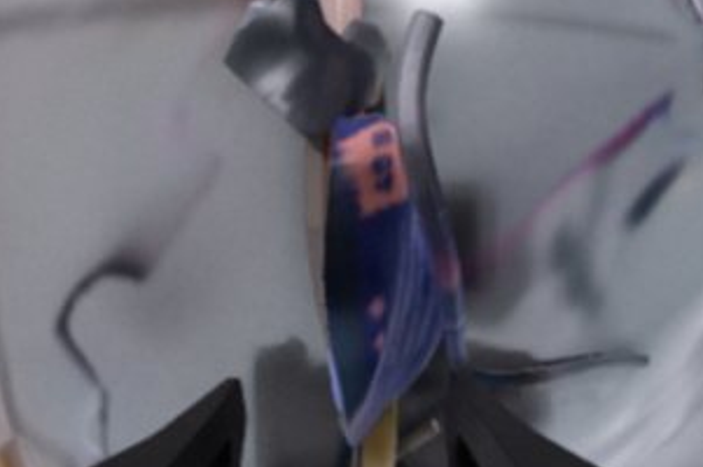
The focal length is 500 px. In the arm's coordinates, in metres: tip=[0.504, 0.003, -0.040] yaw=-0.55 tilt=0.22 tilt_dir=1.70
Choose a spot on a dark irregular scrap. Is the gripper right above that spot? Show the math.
Dark irregular scrap: at (307, 99)
Where the gripper would land: (364, 331)
Offset right in the image ≈ -0.008 m
Offset up in the image ≈ 0.067 m
Image right, in the arm's axes = (cos(yaw), sin(yaw)) = (cos(-0.55), sin(-0.55)) = (0.853, -0.523)
Image up, in the arm's axes = (-sin(yaw), cos(yaw)) = (0.523, 0.853)
Move = offset right × image right + offset up × image up = -0.008 × (0.853, -0.523) + 0.067 × (0.523, 0.853) = (0.028, 0.061) m
Target = tip + move = (0.504, 0.003) + (0.028, 0.061) = (0.532, 0.064) m
Distance to move = √(0.028² + 0.061²) = 0.067 m
Lined up (within 0.02 m)? 0.067 ≥ 0.02, so no
